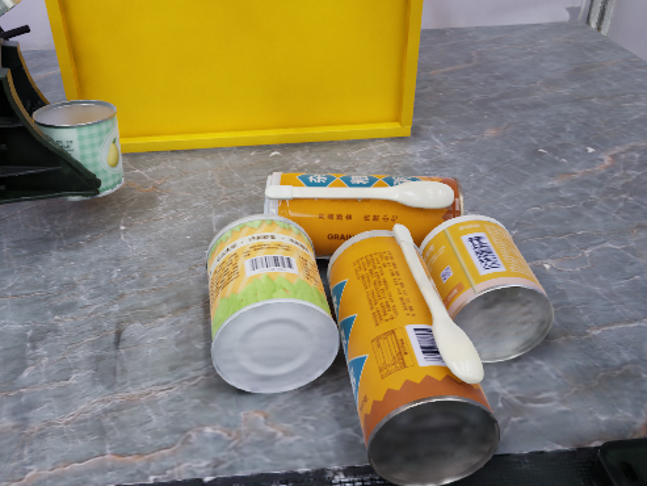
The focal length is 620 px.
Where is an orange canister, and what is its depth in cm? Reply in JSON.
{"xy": [398, 409], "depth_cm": 30.1}
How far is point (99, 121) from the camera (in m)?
0.493
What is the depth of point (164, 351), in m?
0.423
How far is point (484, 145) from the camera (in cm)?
65.0
